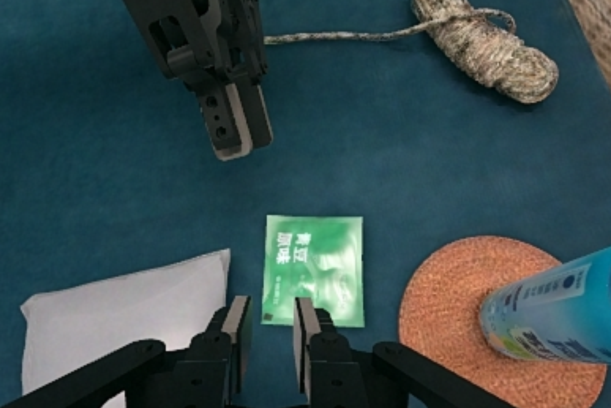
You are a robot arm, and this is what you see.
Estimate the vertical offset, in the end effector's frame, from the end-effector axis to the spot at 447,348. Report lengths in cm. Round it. down by 8 cm
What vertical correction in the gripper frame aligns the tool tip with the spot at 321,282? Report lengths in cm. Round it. down by 3 cm
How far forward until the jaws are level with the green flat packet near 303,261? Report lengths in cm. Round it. around 17 cm
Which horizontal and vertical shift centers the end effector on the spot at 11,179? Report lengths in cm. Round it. left by 28 cm, up by 5 cm
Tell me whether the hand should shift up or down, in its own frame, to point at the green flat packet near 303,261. down
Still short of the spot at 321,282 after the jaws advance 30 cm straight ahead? no
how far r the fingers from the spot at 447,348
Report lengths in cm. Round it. around 20 cm
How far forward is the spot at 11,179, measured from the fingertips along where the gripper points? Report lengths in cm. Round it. around 26 cm
